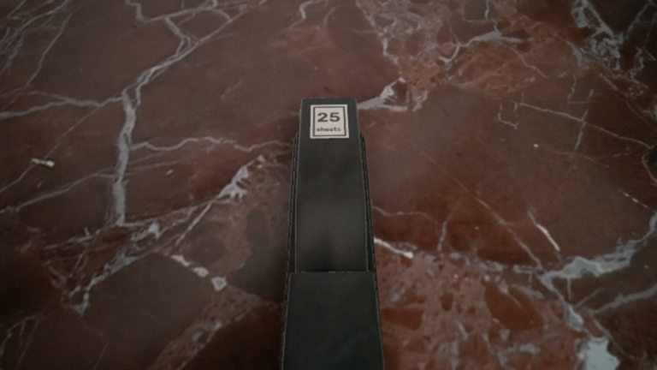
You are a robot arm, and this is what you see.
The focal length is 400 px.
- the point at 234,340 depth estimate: 15.5 cm
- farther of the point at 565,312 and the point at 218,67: The point at 218,67
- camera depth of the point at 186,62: 23.0 cm
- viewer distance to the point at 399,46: 23.4 cm
